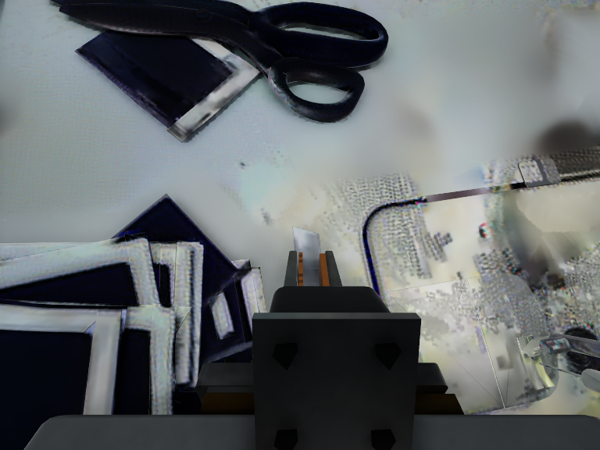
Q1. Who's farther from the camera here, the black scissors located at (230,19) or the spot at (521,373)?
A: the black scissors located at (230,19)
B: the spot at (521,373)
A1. A

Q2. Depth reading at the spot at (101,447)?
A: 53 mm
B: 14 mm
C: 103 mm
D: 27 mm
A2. A

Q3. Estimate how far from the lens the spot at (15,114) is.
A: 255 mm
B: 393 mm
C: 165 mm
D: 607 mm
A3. C

